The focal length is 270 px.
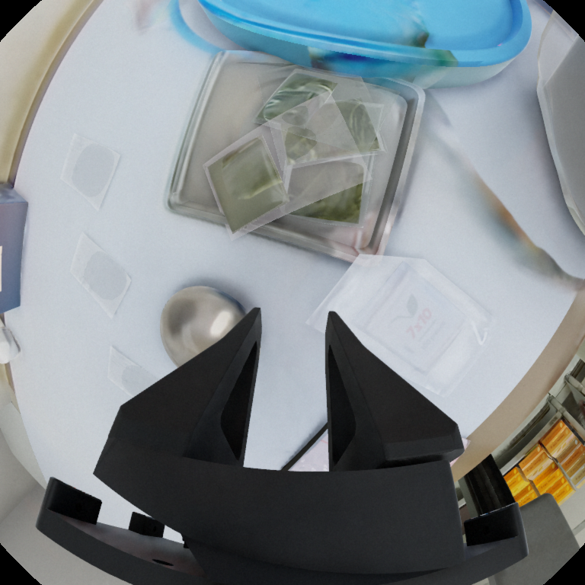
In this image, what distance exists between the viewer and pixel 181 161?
0.579ft

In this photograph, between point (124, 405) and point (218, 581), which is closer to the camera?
point (218, 581)

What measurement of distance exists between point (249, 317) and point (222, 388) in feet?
0.14

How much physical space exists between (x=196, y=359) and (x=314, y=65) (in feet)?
0.66

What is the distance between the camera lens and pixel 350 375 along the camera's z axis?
69mm

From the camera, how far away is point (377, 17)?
0.355ft

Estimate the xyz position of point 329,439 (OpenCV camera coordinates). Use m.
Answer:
(0.015, 0.058, 0.093)

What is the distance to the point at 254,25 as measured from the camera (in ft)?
0.38

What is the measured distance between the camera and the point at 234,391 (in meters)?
0.10

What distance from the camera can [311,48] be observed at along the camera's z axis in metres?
0.12

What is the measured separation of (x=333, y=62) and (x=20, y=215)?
40.8cm

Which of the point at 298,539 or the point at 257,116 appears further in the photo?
the point at 257,116

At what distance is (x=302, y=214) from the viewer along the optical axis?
0.18 metres

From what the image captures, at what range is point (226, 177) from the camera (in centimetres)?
16.6

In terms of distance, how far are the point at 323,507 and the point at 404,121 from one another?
21.1cm

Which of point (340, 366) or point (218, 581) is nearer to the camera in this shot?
point (218, 581)

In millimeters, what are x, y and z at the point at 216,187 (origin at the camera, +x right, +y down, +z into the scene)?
(-54, -75, 174)
